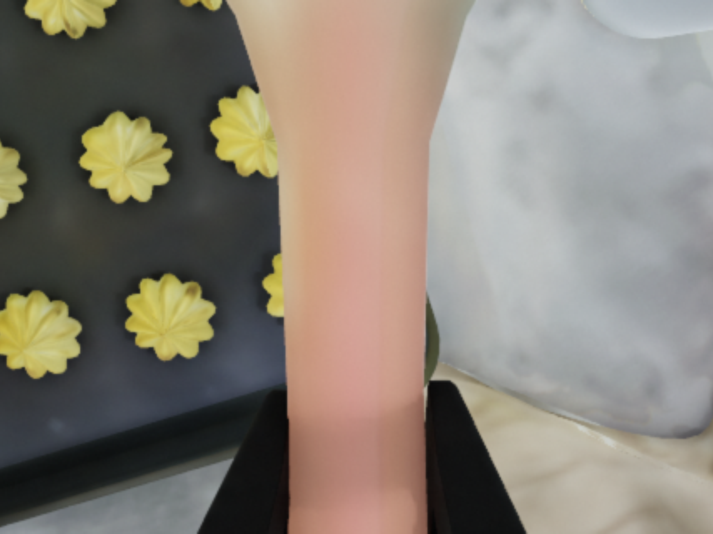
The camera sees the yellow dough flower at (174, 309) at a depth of 36cm.
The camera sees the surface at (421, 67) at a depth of 10cm.
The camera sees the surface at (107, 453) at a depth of 38cm.
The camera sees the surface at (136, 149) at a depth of 35cm.
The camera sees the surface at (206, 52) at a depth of 35cm.
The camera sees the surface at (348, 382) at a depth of 11cm.
